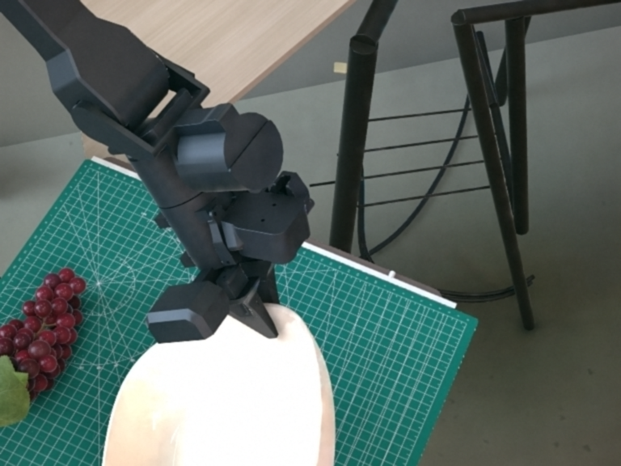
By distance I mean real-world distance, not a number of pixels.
(1) How far do you reckon point [543, 308] is from point [576, 434]?
Solution: approximately 0.23 m
(2) How far apart, point to point, are the red grapes at [46, 352] and point [238, 464]?
Solution: approximately 0.21 m
(3) Okay, the red grapes at [46, 352] versus point [283, 233]: which one's closer to the camera?
Solution: point [283, 233]
(4) Kindly provide the distance between point [610, 85] and point [283, 233].
Solution: approximately 1.58 m
(5) How much depth separates point [576, 434] from point [610, 85]?
Solution: approximately 0.41 m
(6) please estimate depth for point [393, 213]
Solution: approximately 2.13 m
